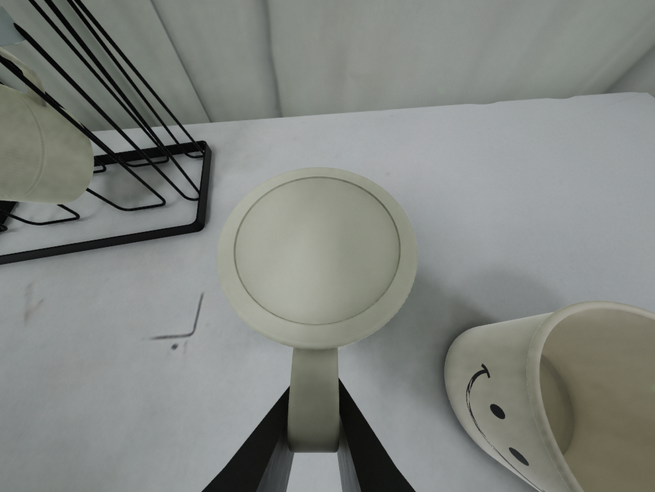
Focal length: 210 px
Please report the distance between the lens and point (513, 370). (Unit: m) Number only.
0.096
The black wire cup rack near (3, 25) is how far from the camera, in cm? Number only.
10.2
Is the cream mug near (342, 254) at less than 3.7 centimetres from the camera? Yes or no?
No
